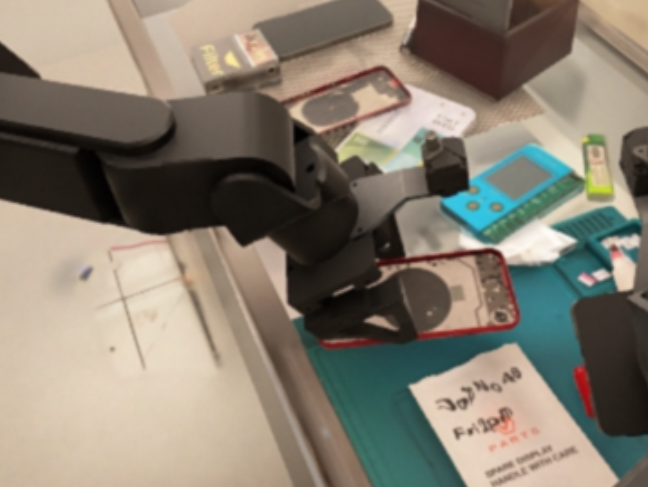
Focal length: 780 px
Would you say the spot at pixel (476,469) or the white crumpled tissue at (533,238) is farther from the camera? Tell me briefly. The white crumpled tissue at (533,238), it's more distant.
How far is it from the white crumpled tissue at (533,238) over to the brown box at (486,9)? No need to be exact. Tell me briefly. ~23 cm
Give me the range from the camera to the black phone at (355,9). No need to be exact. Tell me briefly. Its depth is about 92 cm.
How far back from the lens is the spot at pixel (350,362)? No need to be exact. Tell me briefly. I'd say 60 cm.
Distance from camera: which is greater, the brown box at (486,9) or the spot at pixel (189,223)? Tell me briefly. The farther one is the brown box at (486,9).
